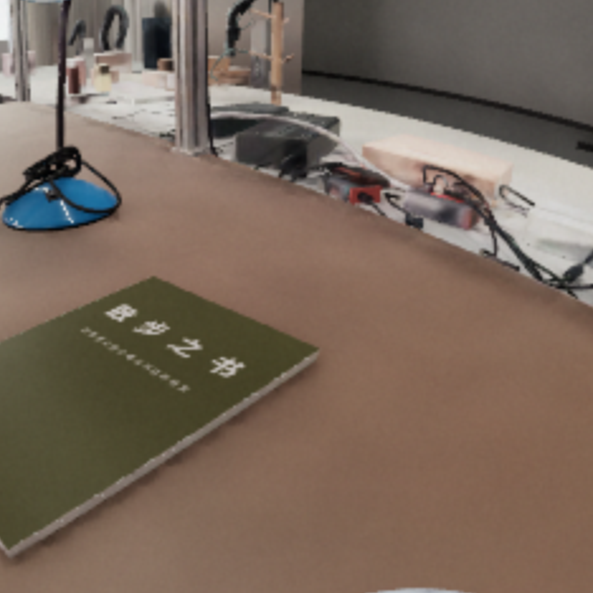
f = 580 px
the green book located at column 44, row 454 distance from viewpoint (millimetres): 279
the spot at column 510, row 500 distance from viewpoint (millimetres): 285
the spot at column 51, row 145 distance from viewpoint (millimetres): 1046
